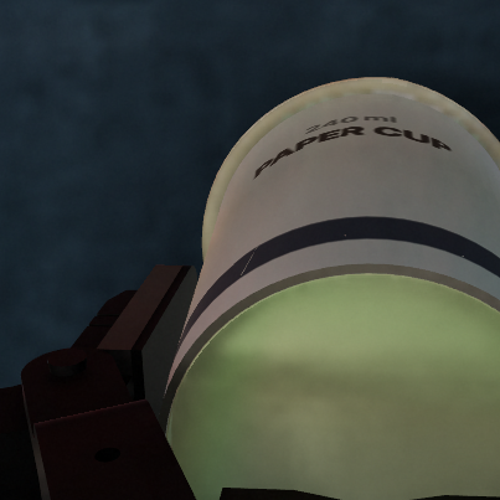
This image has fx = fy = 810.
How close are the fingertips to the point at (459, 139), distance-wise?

Around 4.0 cm, I'd say.

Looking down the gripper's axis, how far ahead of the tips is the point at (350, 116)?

Around 1.6 cm to go.

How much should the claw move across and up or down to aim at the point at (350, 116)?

0.4 cm left and 3.5 cm up.

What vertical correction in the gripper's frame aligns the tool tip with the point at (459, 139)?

It's 3.0 cm up.

